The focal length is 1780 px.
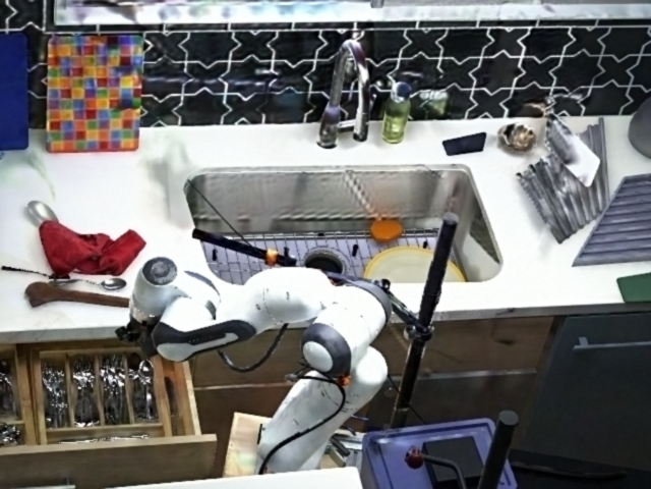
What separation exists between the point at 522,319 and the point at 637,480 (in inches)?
18.45

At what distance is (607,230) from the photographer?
4440mm

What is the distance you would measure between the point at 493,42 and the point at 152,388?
1.235m

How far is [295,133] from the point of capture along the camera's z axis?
4545 millimetres

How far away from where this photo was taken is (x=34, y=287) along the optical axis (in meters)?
4.056

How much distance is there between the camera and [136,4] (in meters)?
4.271

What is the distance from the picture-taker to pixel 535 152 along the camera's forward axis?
15.174 feet

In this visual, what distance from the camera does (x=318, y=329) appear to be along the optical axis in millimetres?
3368

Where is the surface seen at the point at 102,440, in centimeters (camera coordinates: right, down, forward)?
(-50.3, 44.1, 401.3)

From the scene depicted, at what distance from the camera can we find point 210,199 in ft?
14.758

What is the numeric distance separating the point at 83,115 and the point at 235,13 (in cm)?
44.5

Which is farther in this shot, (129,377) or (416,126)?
(416,126)

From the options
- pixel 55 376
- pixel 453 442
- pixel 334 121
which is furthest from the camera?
pixel 334 121

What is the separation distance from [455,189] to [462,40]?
401 millimetres

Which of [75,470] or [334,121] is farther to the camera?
[334,121]

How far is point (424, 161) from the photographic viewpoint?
4542mm

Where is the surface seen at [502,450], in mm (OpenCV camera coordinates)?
(319, 371, 3206)
